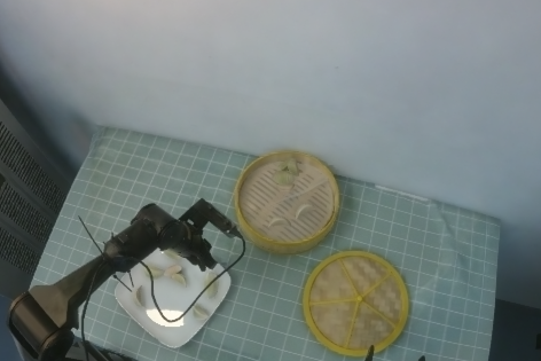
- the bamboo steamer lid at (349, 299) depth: 92.8cm
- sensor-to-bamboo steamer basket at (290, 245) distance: 94.7cm
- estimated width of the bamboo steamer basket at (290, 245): 25.4cm
